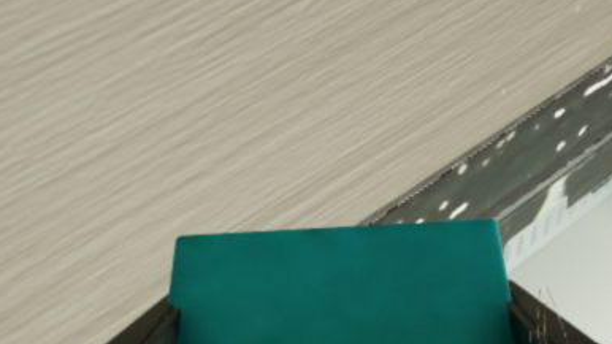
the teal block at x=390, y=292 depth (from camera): 13.2 cm
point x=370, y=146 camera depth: 34.7 cm
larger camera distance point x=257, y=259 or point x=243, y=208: Point x=243, y=208
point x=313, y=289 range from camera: 13.3 cm
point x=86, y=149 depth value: 25.9 cm
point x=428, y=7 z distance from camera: 32.0 cm
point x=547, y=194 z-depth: 46.6 cm
